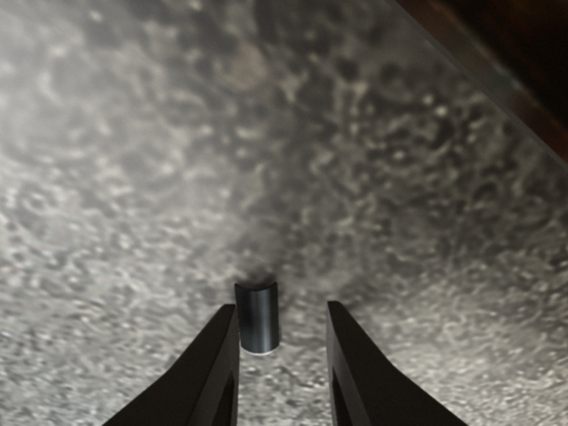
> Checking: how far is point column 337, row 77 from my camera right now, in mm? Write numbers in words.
eighty-four millimetres
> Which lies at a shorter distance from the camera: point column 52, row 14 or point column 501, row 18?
point column 52, row 14
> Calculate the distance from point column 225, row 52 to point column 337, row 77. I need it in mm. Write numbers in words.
twenty millimetres
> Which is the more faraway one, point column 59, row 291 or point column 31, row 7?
point column 59, row 291
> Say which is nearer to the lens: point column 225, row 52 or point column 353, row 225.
point column 225, row 52
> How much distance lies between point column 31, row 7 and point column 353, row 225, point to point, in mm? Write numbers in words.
seventy-one millimetres
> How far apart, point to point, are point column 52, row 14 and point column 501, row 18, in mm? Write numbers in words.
ninety-two millimetres
